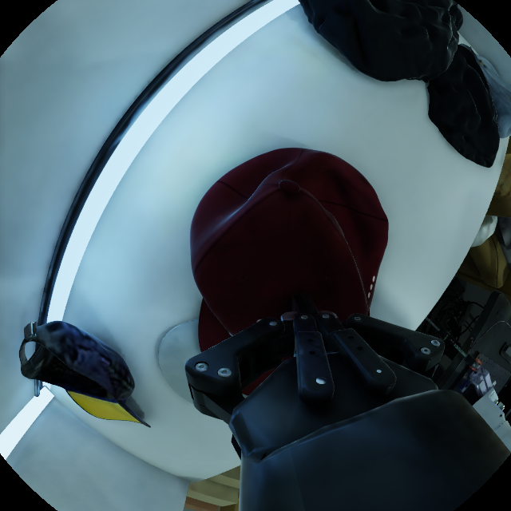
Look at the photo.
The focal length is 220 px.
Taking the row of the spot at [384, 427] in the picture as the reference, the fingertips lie above it.
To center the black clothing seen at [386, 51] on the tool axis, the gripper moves 11.7 cm to the right and 27.1 cm up.
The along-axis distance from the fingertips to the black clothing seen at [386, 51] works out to 4.1 cm.
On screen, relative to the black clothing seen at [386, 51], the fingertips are lower.
